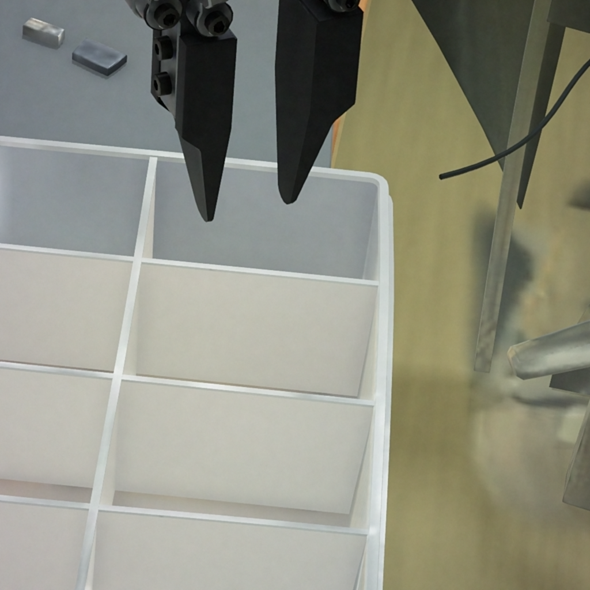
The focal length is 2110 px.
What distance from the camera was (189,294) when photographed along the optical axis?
1.831 ft

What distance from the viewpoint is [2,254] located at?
1.811 ft

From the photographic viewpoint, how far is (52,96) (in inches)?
26.52

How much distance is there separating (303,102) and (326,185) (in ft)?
0.260

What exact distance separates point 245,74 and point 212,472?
19.5cm

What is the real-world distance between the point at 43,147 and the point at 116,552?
13.9 centimetres

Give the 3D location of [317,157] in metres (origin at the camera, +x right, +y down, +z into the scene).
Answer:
(0.007, -0.043, 0.662)

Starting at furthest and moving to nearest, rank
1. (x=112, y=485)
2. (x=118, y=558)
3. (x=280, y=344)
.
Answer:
(x=280, y=344) → (x=112, y=485) → (x=118, y=558)

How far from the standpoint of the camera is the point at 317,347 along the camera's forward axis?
22.39 inches

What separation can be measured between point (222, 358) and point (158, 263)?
3.7 cm

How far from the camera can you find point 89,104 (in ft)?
2.205

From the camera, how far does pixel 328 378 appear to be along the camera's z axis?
22.67 inches

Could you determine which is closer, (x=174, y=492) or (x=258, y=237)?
(x=174, y=492)

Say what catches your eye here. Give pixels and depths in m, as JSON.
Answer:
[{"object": "silver rectangular block", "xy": [28, 30], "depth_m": 0.696}]

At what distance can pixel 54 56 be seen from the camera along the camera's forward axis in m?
0.691

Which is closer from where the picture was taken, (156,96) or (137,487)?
(156,96)

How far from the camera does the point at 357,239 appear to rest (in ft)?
1.967

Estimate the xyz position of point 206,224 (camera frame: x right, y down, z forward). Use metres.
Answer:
(-0.025, -0.020, 0.599)
